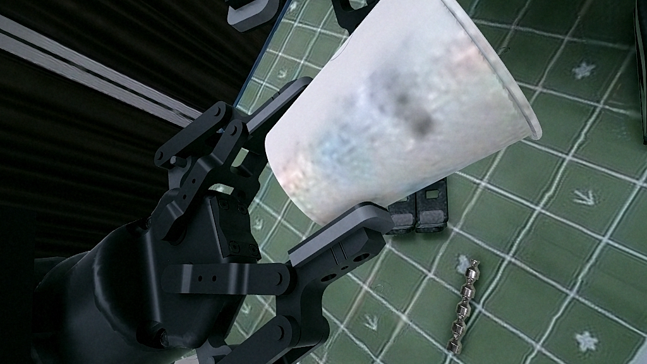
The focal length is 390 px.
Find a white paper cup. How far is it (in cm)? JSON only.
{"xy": [333, 139], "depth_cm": 13.0}
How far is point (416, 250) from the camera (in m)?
0.37
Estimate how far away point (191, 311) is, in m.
0.17
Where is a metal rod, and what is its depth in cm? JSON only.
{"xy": [469, 289], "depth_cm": 32.7}
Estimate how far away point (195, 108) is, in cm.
89.5
